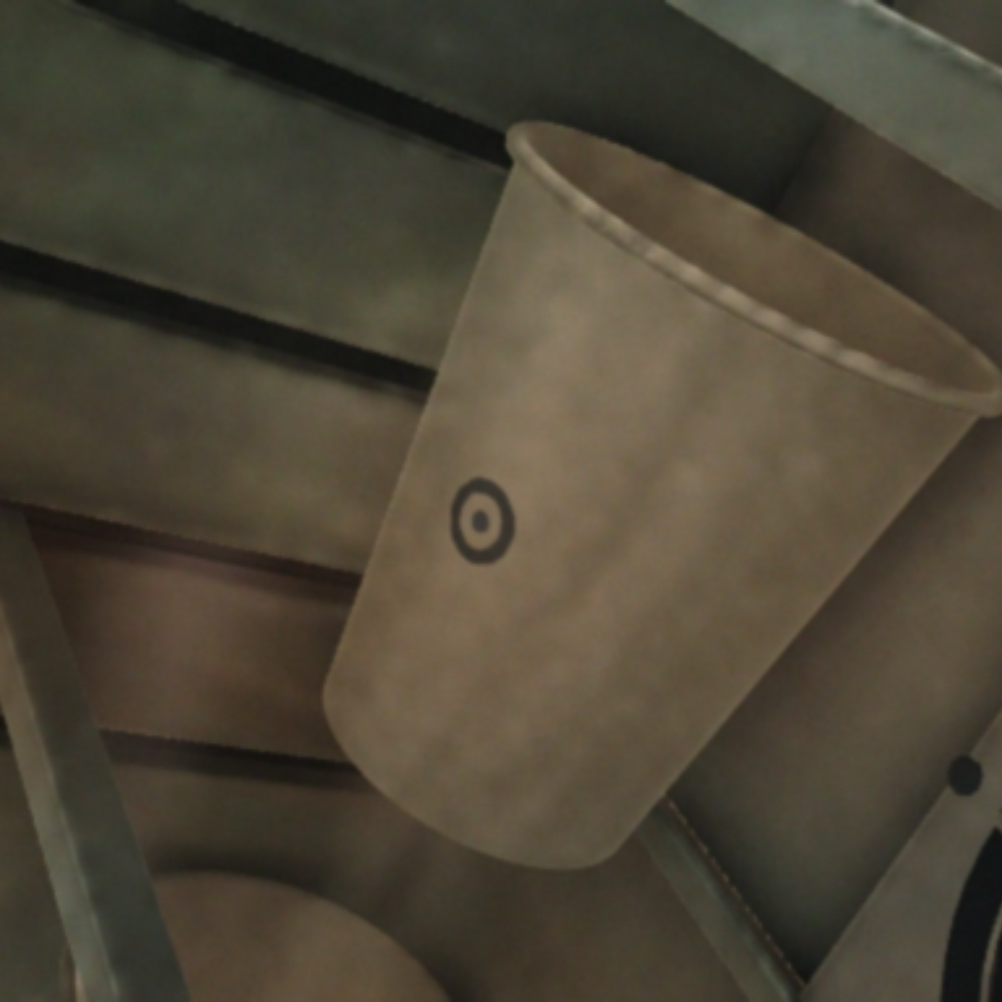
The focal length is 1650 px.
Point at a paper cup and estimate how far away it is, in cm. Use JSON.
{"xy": [637, 343], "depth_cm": 19.5}
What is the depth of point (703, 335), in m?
0.192
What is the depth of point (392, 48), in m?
0.236
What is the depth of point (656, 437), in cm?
19.8
